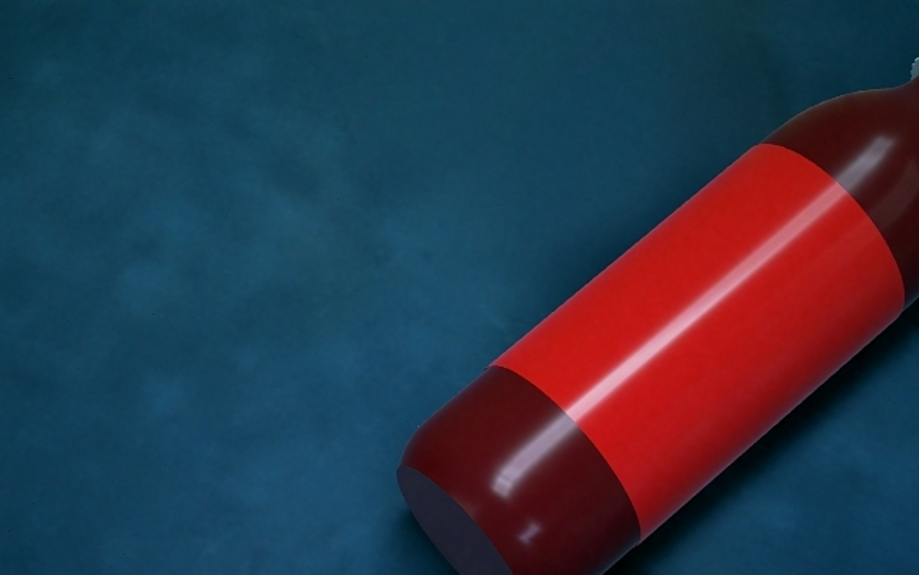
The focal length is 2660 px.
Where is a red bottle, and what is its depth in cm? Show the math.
Pixel: (781, 301)
Opposite edges: (631, 247), (776, 422)
Size in the image = sqrt((776 - 631)^2 + (422 - 247)^2) = 227 px
Physical size ≈ 4.8 cm
Distance from the camera = focal length * physical size / size in the image = 2660 * 4.8 / 227 = 56.2 cm
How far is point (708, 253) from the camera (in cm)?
55.0
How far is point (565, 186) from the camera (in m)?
0.620
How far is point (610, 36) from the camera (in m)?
0.641
